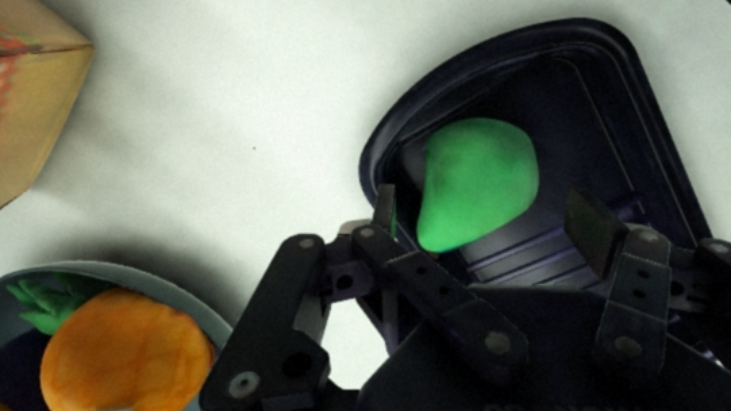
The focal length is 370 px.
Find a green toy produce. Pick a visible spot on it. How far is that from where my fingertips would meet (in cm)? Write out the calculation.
Where the fingertips would meet: pixel (477, 197), depth ≈ 17.2 cm
Green toy produce: pixel (462, 196), depth ≈ 16.8 cm
Forward = object depth - fingertip depth = 16.8 - 17.2 = -0.4 cm
Right of the fingertips ≈ -0.7 cm
Down from the fingertips ≈ 0.0 cm
Straight-line distance = √(forward² + right² + down²) = √((-0.4)² + (-0.7)² + 0.0²) = 0.8 cm
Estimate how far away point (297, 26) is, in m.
0.208
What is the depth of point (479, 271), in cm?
25.7
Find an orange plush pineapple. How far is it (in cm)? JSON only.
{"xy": [89, 375], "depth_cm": 20.6}
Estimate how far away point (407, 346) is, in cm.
8.1
